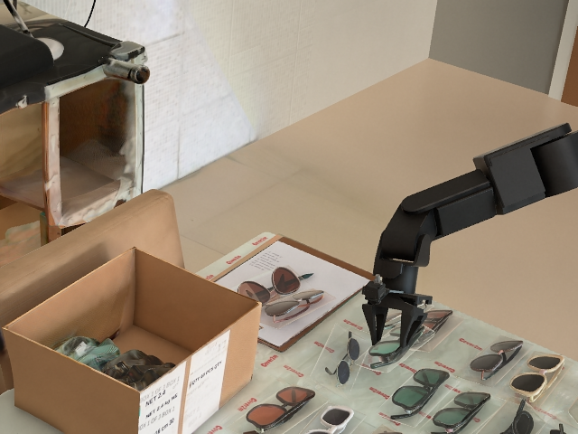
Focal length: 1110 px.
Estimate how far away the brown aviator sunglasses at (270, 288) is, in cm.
210.9
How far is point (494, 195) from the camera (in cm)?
183.8
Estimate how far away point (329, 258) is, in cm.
219.1
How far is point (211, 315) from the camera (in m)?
1.816
